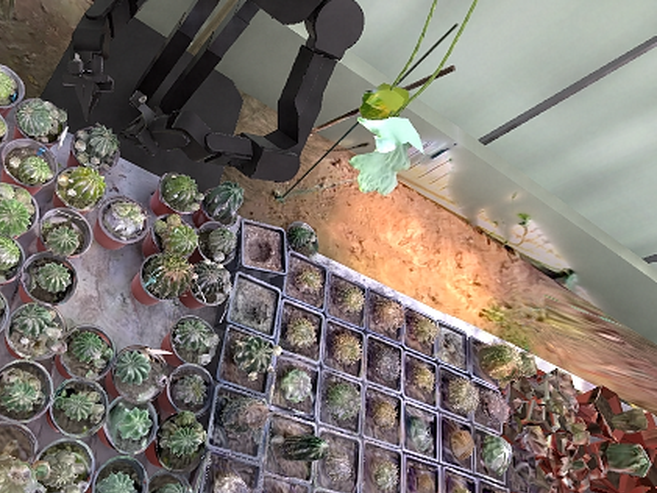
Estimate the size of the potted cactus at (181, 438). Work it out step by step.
True size ~ 12.1 cm
Opposite edges: (165, 469), (194, 415)
Size in pixels = sqrt((194 - 165)**2 + (469 - 415)**2) = 61 px
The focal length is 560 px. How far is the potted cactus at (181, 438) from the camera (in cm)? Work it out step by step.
Distance = focal length * true size / size in pixels = 560 * 12.1 / 61 = 111.1 cm
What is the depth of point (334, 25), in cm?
128.7
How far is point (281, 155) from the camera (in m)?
1.403
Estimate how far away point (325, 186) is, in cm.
252.8
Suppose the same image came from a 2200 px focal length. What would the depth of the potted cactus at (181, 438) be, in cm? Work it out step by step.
Distance = focal length * true size / size in pixels = 2200 * 12.1 / 61 = 436.4 cm
